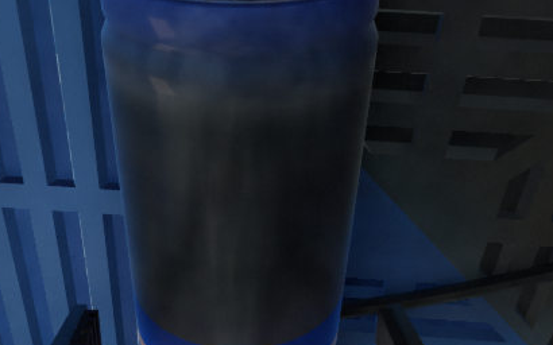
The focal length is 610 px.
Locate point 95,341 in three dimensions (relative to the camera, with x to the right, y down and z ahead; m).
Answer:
(-0.050, 0.046, 0.163)

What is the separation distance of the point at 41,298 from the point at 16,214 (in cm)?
4.0

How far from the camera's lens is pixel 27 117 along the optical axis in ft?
0.599

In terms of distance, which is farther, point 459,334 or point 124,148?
point 459,334

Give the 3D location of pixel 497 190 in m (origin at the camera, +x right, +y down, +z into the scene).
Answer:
(0.068, 0.006, 0.195)

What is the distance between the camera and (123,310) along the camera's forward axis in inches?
9.09

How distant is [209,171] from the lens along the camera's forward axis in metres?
0.122

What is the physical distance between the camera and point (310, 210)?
5.23 inches

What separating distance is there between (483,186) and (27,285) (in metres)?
0.164

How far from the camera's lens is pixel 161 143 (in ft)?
0.401

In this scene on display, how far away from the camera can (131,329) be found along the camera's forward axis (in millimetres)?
236

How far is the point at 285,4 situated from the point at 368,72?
0.029 meters

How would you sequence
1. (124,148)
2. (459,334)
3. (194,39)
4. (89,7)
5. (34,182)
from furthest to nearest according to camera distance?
(459,334), (34,182), (89,7), (124,148), (194,39)

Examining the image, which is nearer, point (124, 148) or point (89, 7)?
point (124, 148)

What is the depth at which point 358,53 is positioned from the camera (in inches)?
4.82

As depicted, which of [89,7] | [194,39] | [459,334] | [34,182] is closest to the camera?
[194,39]

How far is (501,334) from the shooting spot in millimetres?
228

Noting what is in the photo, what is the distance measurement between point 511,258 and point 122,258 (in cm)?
13.4

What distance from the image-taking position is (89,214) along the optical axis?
20.2 cm

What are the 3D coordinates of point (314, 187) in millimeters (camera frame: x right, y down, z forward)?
(8, 3, 130)

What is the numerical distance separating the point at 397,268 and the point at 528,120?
0.212 feet

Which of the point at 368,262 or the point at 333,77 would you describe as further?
the point at 368,262

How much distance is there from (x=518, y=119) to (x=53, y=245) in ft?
0.509
